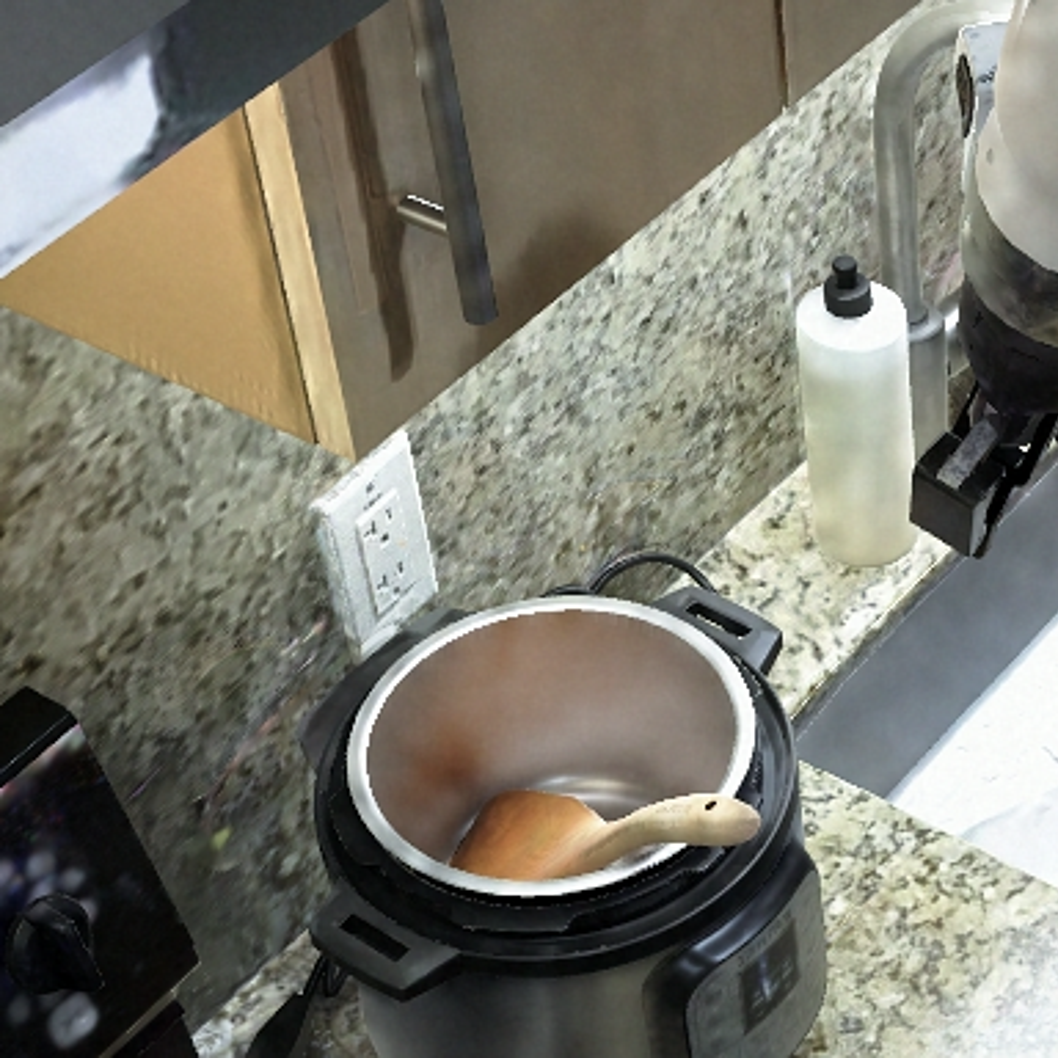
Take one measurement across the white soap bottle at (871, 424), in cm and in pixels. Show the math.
Actual span ≈ 6.3 cm
Opposite edges: (804, 429), (911, 422)
Span in pixels = √((911 - 804)² + (429 - 422)²) = 107 px
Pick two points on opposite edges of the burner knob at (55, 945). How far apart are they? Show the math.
Actual span ≈ 4.3 cm
Opposite edges: (55, 892), (55, 991)
Span in pixels = 991 - 892 = 99 px
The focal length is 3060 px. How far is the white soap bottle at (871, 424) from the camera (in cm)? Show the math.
Distance from the camera = focal length · actual span / span in pixels = 3060 · 6.3 / 107 = 180.2 cm
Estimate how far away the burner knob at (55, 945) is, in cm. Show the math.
Distance from the camera = focal length · actual span / span in pixels = 3060 · 4.3 / 99 = 132.9 cm
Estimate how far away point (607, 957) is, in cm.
141.7
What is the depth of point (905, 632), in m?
1.868
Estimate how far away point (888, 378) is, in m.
1.766
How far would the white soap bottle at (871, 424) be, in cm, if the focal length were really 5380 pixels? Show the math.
Distance from the camera = focal length · actual span / span in pixels = 5380 · 6.3 / 107 = 316.8 cm
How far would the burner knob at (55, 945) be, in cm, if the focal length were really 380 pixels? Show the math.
Distance from the camera = focal length · actual span / span in pixels = 380 · 4.3 / 99 = 16.5 cm
